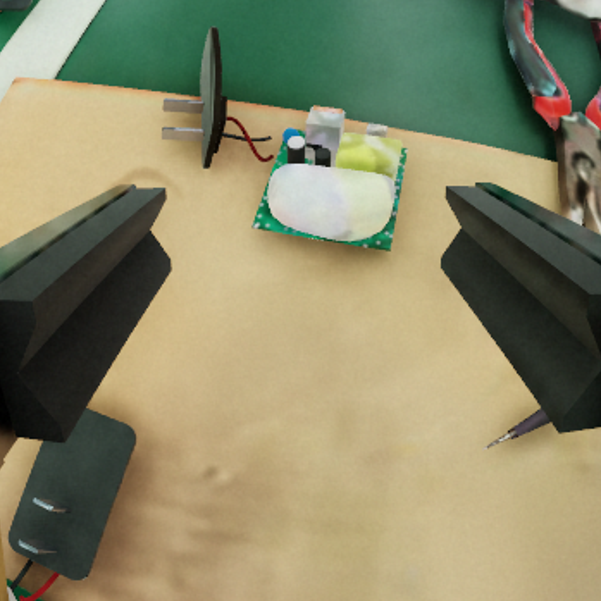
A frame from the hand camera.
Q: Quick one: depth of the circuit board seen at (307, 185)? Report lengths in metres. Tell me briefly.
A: Maybe 0.16 m.
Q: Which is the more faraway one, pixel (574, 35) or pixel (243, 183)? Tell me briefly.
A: Probably pixel (574, 35).
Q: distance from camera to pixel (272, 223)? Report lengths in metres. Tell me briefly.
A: Somewhere near 0.18 m.
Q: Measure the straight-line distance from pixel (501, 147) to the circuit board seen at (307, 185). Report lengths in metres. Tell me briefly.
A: 0.10 m or so.
